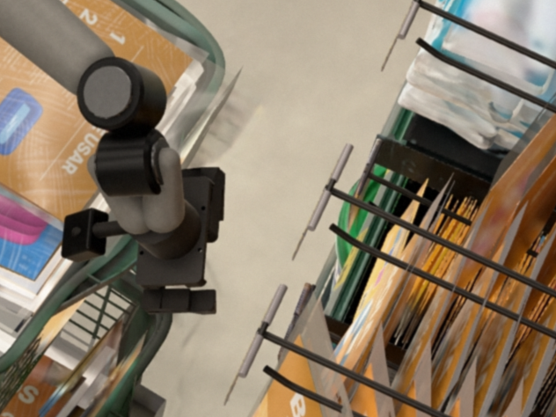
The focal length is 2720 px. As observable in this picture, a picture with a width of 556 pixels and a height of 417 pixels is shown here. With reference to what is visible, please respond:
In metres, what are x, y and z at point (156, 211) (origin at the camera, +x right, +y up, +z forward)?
(-0.107, -0.003, 2.392)

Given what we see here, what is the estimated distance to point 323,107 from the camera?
159.97 inches

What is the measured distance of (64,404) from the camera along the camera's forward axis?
3.29m

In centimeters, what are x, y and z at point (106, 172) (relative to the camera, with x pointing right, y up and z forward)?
(-15.0, 3.1, 236.7)

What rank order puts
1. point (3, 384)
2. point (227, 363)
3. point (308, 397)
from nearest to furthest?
1. point (308, 397)
2. point (3, 384)
3. point (227, 363)

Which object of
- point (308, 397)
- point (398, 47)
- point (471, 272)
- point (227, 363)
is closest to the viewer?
point (308, 397)

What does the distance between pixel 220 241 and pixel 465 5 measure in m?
1.46

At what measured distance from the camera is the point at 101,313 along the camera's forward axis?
3.44m

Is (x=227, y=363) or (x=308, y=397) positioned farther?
(x=227, y=363)

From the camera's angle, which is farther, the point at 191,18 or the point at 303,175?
the point at 303,175

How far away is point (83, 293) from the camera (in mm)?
2782

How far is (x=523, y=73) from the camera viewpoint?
248.0 centimetres

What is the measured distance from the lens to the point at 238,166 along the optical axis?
156.90 inches

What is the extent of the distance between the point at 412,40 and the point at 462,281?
74.52 inches

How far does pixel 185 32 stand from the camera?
295.7cm

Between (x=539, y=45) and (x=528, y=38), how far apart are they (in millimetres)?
12

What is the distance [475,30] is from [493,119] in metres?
0.46

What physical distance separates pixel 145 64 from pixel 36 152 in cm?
16.8

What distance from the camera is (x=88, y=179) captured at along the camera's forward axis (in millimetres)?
2821

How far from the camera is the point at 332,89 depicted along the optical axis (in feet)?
13.40

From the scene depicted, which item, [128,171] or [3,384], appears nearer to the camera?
[128,171]

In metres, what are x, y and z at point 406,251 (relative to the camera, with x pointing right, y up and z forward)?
(0.100, -0.033, 2.115)

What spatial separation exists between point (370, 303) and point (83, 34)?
0.39 metres
